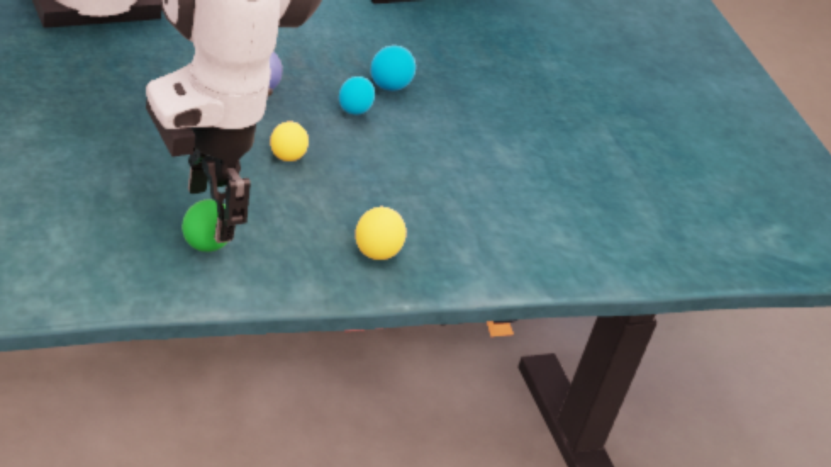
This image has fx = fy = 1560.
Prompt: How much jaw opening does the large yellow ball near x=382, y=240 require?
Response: The real width of the large yellow ball near x=382, y=240 is roughly 0.06 m.

